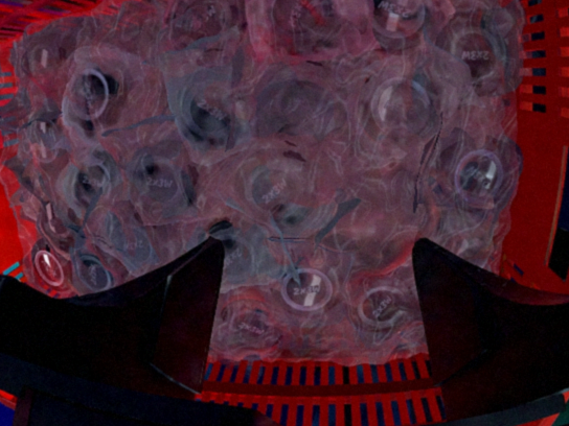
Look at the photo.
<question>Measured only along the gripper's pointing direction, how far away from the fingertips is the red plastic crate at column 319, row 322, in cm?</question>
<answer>4 centimeters</answer>
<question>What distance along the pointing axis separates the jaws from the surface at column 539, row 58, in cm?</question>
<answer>17 centimeters</answer>
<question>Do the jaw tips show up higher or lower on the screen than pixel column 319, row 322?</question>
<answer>higher</answer>
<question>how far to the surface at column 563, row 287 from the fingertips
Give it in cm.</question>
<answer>24 centimeters</answer>
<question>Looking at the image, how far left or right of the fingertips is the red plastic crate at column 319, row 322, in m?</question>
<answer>right: 0.01 meters</answer>
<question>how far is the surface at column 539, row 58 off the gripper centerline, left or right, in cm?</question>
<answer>right: 20 centimeters</answer>
